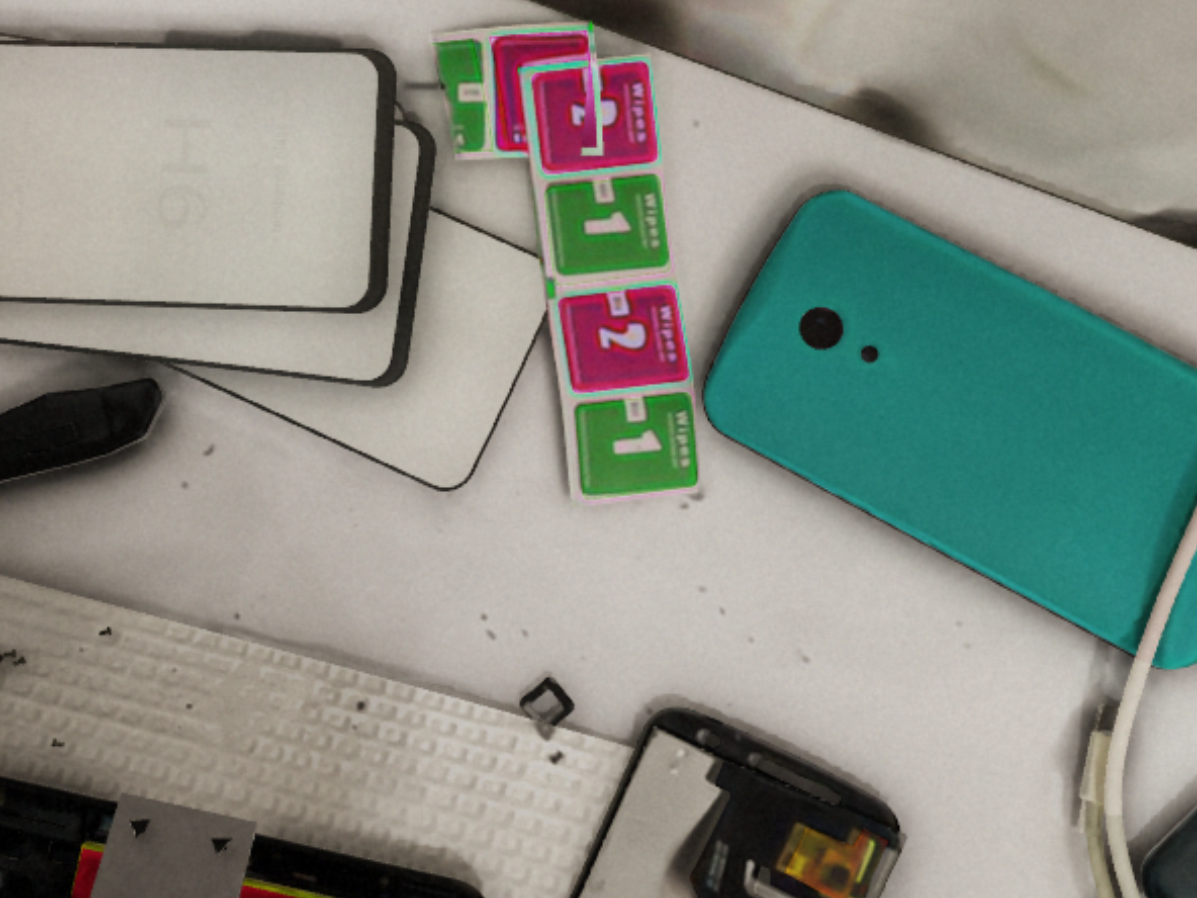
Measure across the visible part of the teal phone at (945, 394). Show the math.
True size ≈ 12.2 cm
Opposite edges: (748, 289), (1188, 525)
Size in pixels = √((1188 - 748)² + (525 - 289)²) = 499 px
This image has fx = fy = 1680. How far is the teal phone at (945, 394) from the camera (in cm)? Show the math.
Distance = focal length · true size / size in pixels = 1680 · 12.2 / 499 = 41.1 cm
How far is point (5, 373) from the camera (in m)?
0.449
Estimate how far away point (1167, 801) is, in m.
0.420
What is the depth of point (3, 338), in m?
0.443
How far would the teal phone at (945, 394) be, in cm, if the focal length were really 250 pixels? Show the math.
Distance = focal length · true size / size in pixels = 250 · 12.2 / 499 = 6.1 cm
